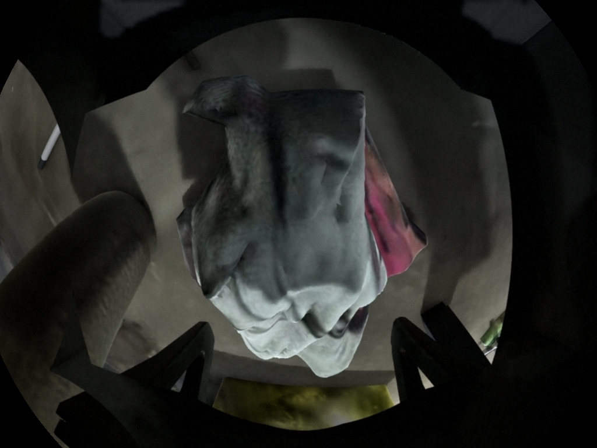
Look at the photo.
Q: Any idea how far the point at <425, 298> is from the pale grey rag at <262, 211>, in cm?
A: 26.9 cm
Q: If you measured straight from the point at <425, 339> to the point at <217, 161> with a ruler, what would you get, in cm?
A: 19.4 cm
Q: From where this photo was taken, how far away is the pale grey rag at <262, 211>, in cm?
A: 9.9 cm
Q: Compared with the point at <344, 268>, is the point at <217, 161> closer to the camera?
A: No
